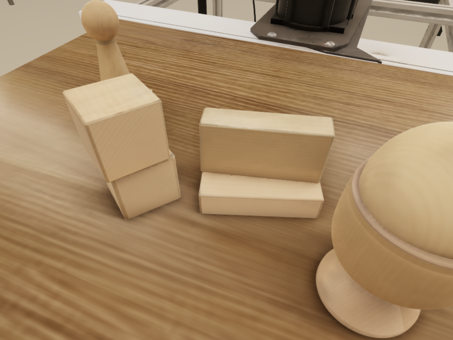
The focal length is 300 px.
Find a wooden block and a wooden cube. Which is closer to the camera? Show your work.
Wooden block: pixel (260, 148), depth: about 14.3 cm
Wooden cube: pixel (103, 109), depth: about 11.6 cm
Compare the depths: 11.6 < 14.3
Closer: wooden cube
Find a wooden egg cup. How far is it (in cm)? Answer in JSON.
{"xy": [356, 274], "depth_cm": 9.5}
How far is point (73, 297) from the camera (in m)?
0.129
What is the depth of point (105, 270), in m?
0.137
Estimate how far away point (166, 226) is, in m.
0.154
